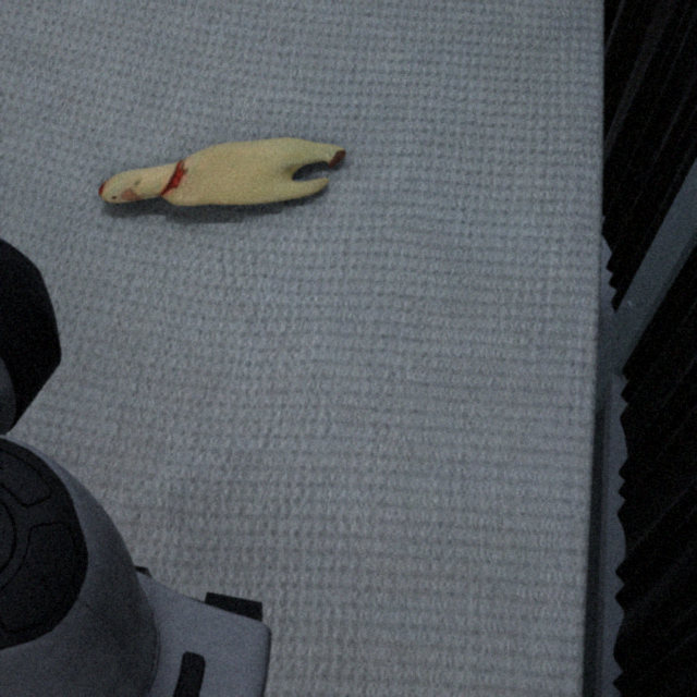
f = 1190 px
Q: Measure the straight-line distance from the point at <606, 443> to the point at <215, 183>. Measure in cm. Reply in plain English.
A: Roughly 78.1 cm.
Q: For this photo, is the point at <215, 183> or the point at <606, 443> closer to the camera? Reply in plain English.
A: It looks like the point at <215, 183> is nearer.
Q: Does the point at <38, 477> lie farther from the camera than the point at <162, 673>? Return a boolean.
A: False
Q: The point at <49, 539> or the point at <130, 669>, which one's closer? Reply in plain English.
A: The point at <49, 539> is the nearer one.
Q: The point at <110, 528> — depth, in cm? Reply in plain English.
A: 39.2 cm.
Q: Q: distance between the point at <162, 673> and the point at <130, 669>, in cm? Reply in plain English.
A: Close to 3.3 cm.
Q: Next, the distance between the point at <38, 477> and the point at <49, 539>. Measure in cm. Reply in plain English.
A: They're about 2.0 cm apart.
